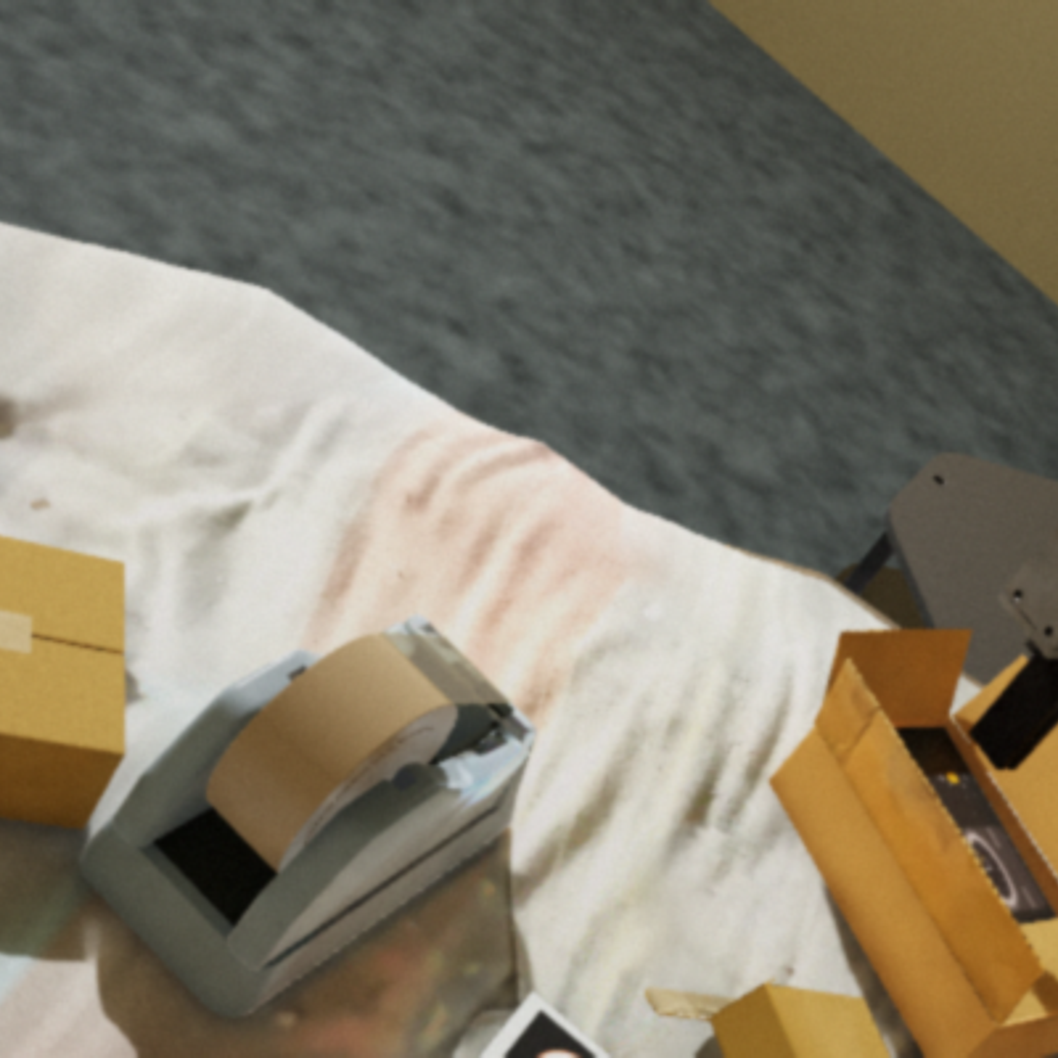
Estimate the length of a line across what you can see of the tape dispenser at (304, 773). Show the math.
Actual size ≈ 10.0 cm
Edge pixels: (240, 835), (415, 669)
Size in pixels = √((415 − 240)² + (835 − 669)²) = 241 px
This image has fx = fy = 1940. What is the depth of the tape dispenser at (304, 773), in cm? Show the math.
Depth = focal length × actual size ÷ size in pixels = 1940 × 10.0 ÷ 241 = 80.5 cm
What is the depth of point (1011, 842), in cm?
114.1
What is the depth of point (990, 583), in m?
1.715
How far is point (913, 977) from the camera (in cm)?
105.0
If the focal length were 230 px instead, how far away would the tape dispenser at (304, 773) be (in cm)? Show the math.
Depth = focal length × actual size ÷ size in pixels = 230 × 10.0 ÷ 241 = 9.5 cm
